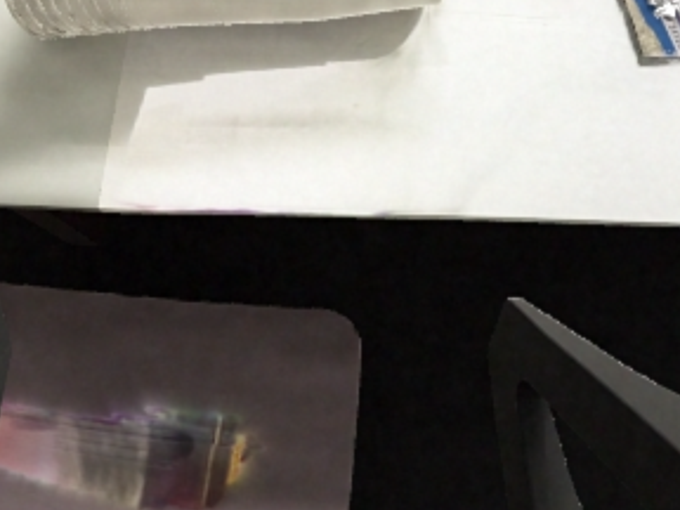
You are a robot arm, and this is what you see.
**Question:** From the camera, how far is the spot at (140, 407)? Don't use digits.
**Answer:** Forty-five centimetres

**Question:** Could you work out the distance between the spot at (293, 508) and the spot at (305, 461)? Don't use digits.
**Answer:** Three centimetres

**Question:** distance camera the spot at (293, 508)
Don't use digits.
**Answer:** Forty-three centimetres

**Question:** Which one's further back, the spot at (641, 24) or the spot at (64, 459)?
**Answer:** The spot at (64, 459)

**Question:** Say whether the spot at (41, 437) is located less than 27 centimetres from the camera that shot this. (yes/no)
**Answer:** No

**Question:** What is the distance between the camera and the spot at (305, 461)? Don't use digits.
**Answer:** Forty-four centimetres

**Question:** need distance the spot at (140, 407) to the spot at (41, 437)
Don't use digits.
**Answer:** Eight centimetres

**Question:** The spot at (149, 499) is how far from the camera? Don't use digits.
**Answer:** Forty-three centimetres

